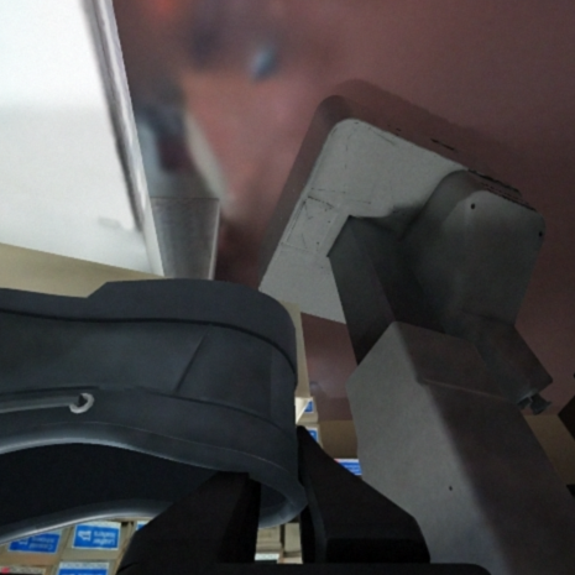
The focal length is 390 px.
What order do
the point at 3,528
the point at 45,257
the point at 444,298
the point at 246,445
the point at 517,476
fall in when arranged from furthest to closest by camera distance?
the point at 444,298
the point at 517,476
the point at 45,257
the point at 3,528
the point at 246,445

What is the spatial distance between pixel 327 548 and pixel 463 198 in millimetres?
816

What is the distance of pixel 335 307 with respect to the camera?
1.07 m

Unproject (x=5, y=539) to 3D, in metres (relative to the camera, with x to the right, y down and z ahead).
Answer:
(-0.104, 0.093, 0.137)

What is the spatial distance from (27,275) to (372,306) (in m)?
0.54

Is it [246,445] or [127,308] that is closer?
[246,445]

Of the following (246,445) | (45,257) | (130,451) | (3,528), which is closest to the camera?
(246,445)

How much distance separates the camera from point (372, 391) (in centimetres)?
58.2

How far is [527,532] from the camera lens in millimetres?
361

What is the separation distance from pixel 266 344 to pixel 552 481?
464mm

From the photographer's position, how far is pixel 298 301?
1.05 meters

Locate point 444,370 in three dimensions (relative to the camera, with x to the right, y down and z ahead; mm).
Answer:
(218, 117, 533)

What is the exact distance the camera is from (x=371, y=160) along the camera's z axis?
32.49 inches

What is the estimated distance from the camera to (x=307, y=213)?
35.11 inches

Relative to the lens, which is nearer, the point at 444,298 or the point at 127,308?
the point at 127,308

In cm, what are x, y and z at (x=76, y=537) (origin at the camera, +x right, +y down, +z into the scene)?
(-62.1, 73.7, 109.3)

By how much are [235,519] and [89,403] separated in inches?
2.32

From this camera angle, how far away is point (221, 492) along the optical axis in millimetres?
94

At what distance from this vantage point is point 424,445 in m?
0.45

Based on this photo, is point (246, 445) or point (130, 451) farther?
point (130, 451)

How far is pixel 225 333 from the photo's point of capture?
0.456 ft

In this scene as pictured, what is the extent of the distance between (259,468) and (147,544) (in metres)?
0.04

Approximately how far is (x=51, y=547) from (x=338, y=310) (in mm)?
1075
